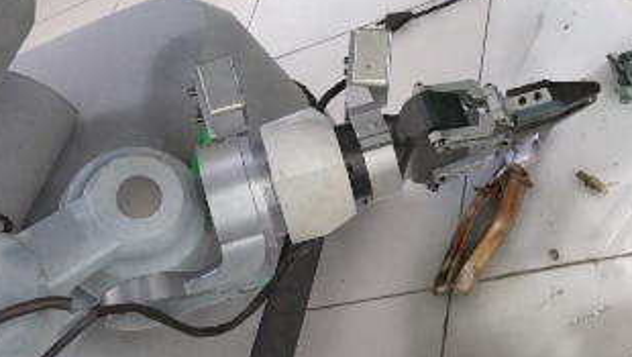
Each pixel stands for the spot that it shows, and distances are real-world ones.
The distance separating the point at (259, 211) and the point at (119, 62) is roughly 34.2 cm.
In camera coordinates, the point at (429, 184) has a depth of 61.9 cm.
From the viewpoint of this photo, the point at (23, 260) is 51.6 cm away.
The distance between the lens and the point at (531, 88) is 58.0 cm.
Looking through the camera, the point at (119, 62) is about 83.9 cm away.
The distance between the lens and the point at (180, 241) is 55.7 cm.
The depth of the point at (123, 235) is 53.3 cm.
